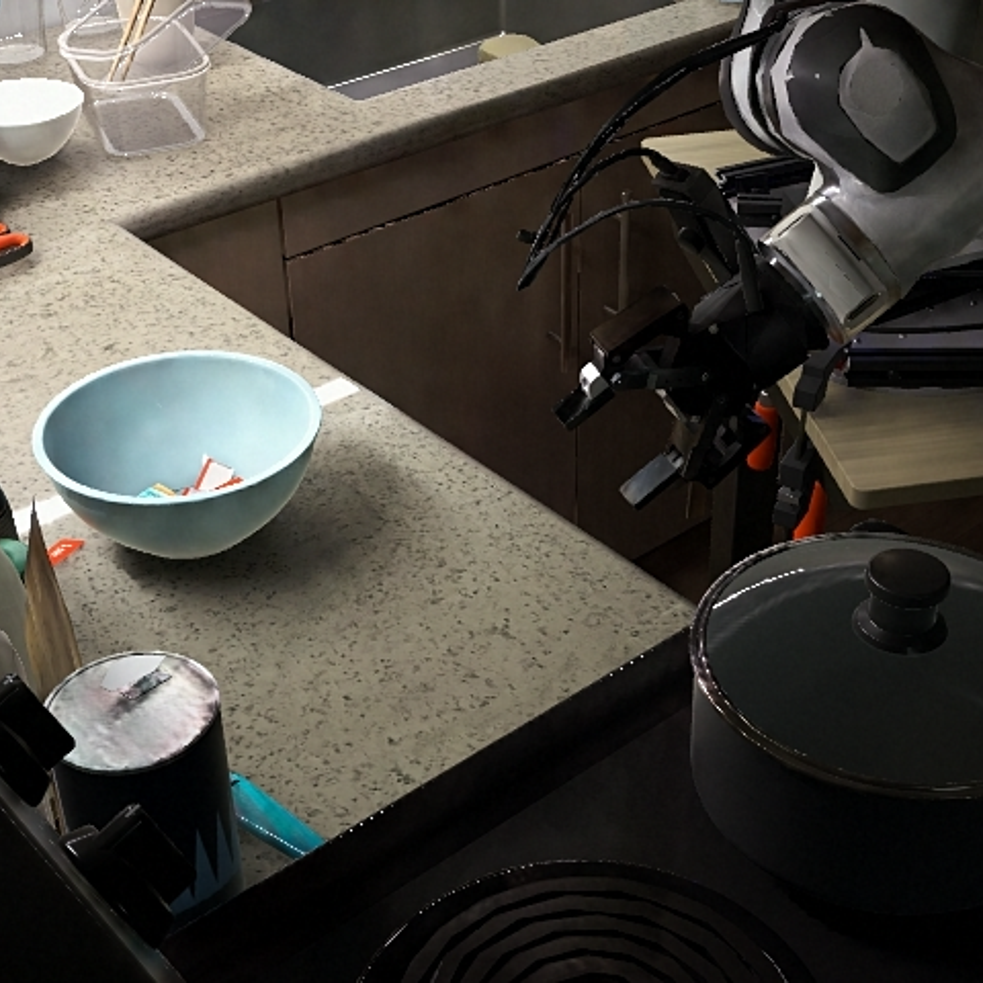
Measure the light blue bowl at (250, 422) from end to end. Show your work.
Physical size ≈ 17.2 cm
Edge pixels: (35, 454), (310, 454)
Size in pixels = 310 − 35 = 275 px
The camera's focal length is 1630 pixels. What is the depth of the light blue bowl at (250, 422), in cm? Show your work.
Distance = focal length × physical size ÷ size in pixels = 1630 × 17.2 ÷ 275 = 101.9 cm
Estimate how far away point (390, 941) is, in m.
0.747
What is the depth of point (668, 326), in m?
0.999
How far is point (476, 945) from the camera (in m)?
0.734
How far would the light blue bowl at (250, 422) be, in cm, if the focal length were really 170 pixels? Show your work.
Distance = focal length × physical size ÷ size in pixels = 170 × 17.2 ÷ 275 = 10.6 cm
